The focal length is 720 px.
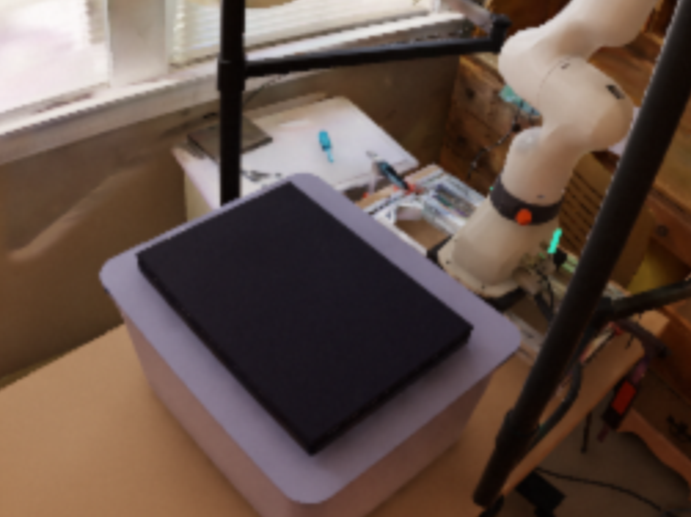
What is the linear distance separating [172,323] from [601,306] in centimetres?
57.0

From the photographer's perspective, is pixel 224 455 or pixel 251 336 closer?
pixel 251 336

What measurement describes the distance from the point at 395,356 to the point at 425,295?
0.108 metres

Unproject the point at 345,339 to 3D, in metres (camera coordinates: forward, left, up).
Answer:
(0.830, 0.000, -0.094)

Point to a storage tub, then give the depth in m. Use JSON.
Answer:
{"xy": [194, 391], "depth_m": 0.800}

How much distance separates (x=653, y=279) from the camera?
1.641m

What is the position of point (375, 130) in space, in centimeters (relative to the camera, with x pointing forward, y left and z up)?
(168.3, -7.1, 30.4)

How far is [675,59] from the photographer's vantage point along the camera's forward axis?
0.473 meters

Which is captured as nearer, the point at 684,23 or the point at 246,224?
the point at 684,23

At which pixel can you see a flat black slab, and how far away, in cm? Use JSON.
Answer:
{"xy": [287, 320], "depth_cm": 84.5}

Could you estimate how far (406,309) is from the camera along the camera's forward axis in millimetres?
872

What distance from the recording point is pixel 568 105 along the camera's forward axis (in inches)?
38.51

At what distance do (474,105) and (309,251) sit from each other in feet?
3.855

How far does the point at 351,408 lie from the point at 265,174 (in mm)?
849

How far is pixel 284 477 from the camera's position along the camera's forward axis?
730 mm

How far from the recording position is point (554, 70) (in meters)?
1.000

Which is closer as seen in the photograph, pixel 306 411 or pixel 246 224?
pixel 306 411

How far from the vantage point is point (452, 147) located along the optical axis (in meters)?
2.121

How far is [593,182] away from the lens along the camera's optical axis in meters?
1.487
